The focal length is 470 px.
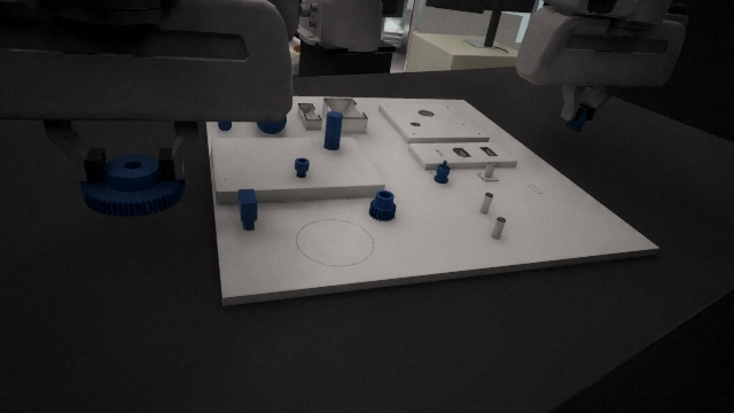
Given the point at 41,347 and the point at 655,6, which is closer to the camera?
the point at 41,347

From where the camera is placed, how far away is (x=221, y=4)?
0.848ft

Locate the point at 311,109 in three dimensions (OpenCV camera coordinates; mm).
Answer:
(-70, -122, 593)

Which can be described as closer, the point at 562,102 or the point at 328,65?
the point at 562,102

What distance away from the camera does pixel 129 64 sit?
26.0 centimetres

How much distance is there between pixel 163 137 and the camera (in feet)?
1.66

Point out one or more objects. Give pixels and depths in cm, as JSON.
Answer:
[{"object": "large blue gear", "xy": [146, 192], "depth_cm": 30.4}, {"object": "small blue gear", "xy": [380, 203], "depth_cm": 40.2}, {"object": "blue peg", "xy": [333, 137], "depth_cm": 47.5}]

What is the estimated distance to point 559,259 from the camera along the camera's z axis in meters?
0.39

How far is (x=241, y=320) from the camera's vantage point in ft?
0.99

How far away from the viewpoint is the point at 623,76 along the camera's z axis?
53.5cm

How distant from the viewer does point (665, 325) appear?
1.162ft

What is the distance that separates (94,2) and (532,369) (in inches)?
12.62

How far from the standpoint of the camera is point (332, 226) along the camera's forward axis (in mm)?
390

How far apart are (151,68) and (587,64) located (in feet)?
1.45

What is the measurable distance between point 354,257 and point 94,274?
0.591ft

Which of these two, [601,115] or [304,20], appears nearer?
[601,115]

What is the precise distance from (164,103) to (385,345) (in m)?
0.20

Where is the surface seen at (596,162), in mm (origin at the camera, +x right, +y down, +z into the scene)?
(299, -58, 613)
